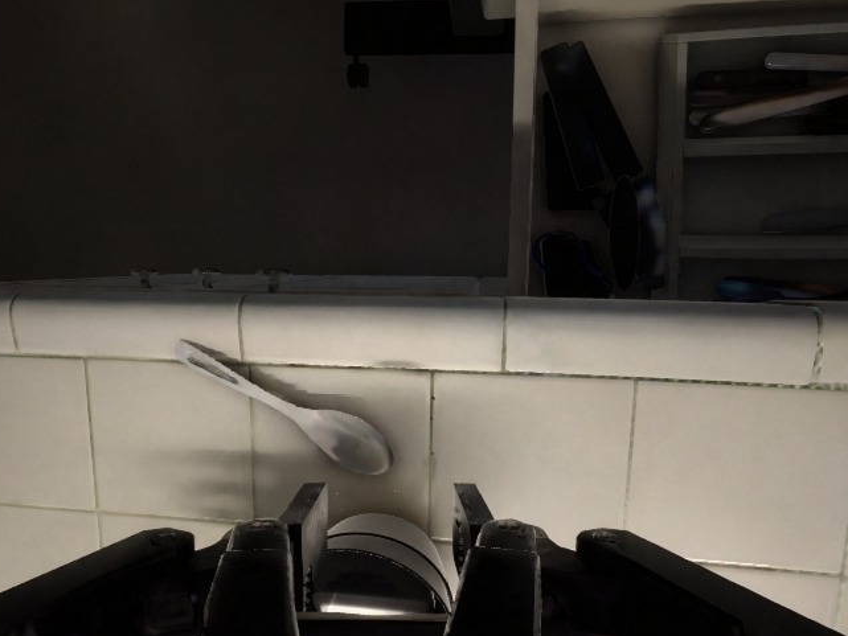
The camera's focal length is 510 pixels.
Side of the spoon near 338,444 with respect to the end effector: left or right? Confirmed: left.
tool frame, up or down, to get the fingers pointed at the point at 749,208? In the end effector's frame, pointing straight at the point at 749,208 requires the gripper to move up.
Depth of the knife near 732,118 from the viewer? 0.390 m.
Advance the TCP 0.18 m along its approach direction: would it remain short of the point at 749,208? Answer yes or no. Yes
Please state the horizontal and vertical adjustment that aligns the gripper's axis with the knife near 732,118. To line the gripper up with the knife near 732,118 in its own frame, it should move 0.256 m to the right and 0.224 m up.
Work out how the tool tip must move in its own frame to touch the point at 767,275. The fingertips need to go 0.304 m to the right, 0.107 m up and 0.264 m forward.
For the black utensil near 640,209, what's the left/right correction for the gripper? Something like 0.192 m to the right.
